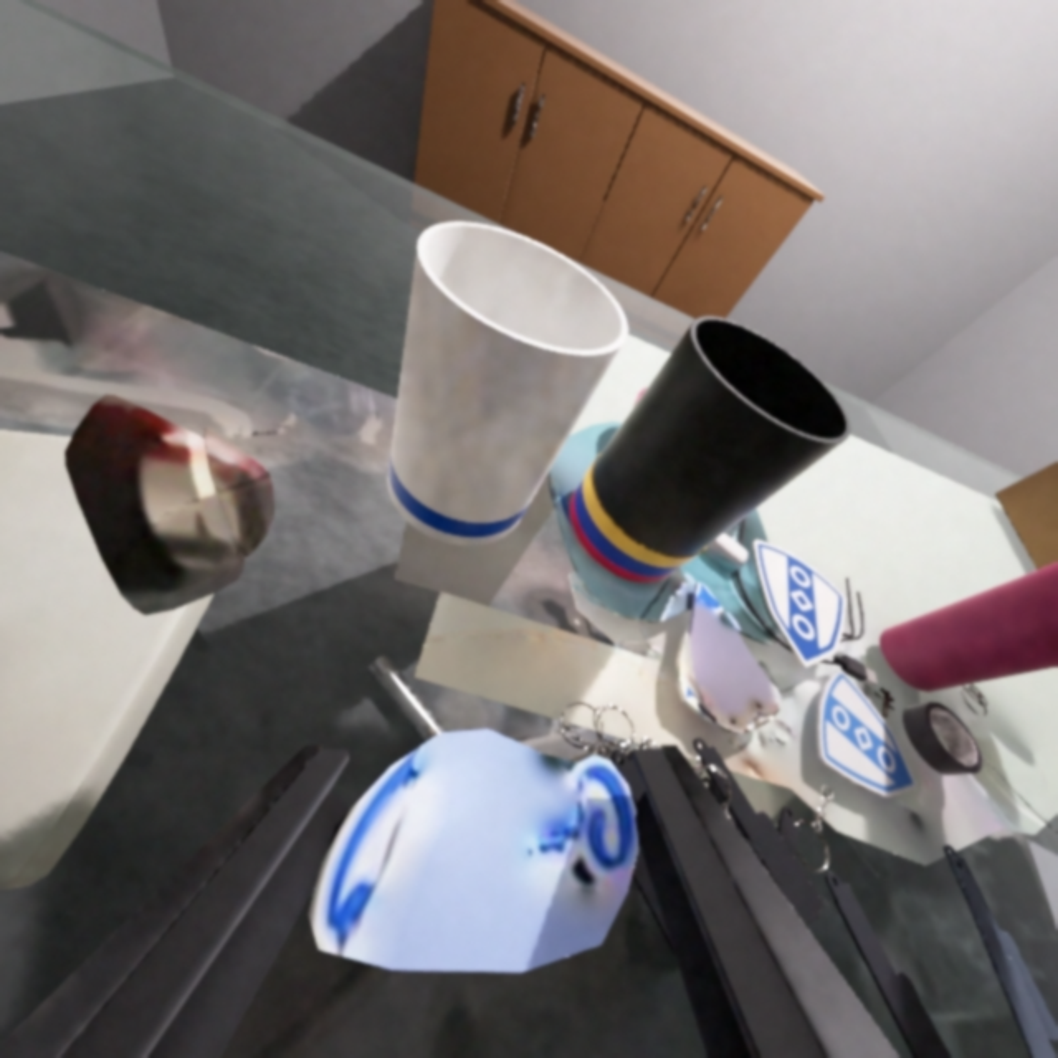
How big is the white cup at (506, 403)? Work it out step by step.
Actual size ~ 17.5 cm
Edge pixels: (489, 542), (528, 238)
Size in pixels = sqrt((528 - 489)**2 + (542 - 238)**2) = 306 px
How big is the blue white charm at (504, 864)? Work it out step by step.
Actual size ~ 7.0 cm
Edge pixels: (342, 826), (626, 894)
Size in pixels = sqrt((626 - 342)**2 + (894 - 826)**2) = 292 px
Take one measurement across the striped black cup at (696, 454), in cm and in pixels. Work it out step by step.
Actual size ~ 9.7 cm
Edge pixels: (646, 389), (745, 517)
Size in pixels = sqrt((745 - 646)**2 + (517 - 389)**2) = 162 px
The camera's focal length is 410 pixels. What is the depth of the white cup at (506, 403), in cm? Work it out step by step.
Distance from the camera = focal length * actual size / size in pixels = 410 * 17.5 / 306 = 23.4 cm
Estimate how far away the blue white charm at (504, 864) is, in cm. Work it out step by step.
Distance from the camera = focal length * actual size / size in pixels = 410 * 7.0 / 292 = 9.8 cm
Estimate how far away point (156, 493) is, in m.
0.209
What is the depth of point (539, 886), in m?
0.095
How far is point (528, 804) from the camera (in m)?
0.107
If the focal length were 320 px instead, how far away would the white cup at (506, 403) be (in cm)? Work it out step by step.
Distance from the camera = focal length * actual size / size in pixels = 320 * 17.5 / 306 = 18.3 cm
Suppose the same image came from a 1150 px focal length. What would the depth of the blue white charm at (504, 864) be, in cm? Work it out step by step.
Distance from the camera = focal length * actual size / size in pixels = 1150 * 7.0 / 292 = 27.6 cm
